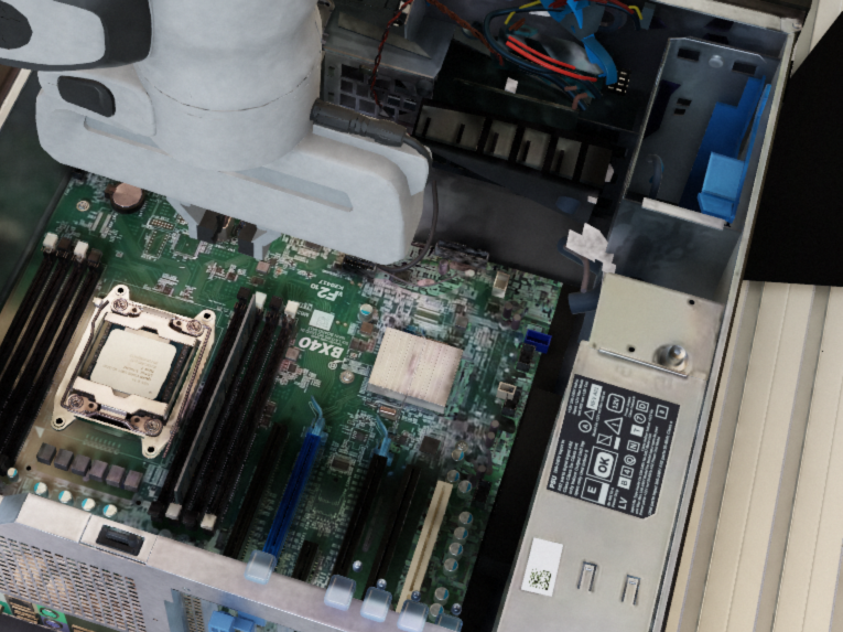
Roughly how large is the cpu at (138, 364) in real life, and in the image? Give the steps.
Physical size: about 4.4 cm
Edge pixels: (102, 349), (169, 378)
Apparent size = sqrt((169 - 102)^2 + (378 - 349)^2) = 73 px
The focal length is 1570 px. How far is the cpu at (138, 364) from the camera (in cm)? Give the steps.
Distance = focal length * physical size / apparent size = 1570 * 4.4 / 73 = 94.6 cm
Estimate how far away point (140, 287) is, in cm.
96.5
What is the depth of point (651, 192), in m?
0.869
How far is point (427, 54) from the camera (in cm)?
94.9
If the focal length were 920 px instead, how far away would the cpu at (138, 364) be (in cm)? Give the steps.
Distance = focal length * physical size / apparent size = 920 * 4.4 / 73 = 55.5 cm
